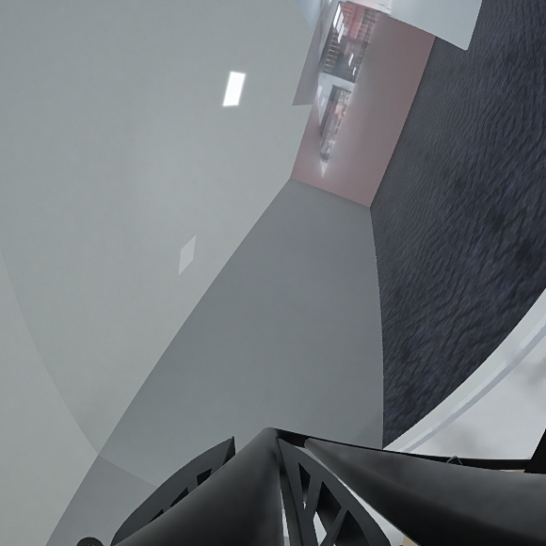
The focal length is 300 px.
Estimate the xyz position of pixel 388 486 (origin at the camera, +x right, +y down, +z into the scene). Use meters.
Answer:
(0.039, 0.070, 0.078)

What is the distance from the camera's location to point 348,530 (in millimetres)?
62

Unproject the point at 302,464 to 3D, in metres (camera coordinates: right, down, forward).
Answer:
(0.010, 0.062, 0.085)

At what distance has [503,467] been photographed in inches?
10.92

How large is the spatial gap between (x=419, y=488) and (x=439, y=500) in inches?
0.82

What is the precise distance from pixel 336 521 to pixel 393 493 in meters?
0.023

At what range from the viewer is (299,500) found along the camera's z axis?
0.224ft

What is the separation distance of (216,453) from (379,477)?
0.061 metres

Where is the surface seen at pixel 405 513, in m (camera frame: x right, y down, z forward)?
(0.035, 0.063, 0.057)

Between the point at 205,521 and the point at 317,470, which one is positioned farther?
the point at 317,470

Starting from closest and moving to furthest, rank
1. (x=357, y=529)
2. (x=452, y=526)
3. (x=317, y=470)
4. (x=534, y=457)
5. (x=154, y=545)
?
(x=154, y=545), (x=452, y=526), (x=357, y=529), (x=317, y=470), (x=534, y=457)

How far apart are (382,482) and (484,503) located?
0.141 ft

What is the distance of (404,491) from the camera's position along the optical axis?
0.068 metres

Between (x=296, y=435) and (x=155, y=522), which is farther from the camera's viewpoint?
(x=296, y=435)

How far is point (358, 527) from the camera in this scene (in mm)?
58

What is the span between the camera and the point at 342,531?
0.066 meters

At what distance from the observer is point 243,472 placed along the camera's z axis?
47 mm

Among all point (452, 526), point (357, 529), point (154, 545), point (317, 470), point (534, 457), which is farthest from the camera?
point (534, 457)

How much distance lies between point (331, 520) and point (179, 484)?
48 millimetres

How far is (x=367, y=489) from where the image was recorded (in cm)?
8.9

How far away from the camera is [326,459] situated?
174 millimetres

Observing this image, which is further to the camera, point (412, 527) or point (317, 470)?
point (317, 470)
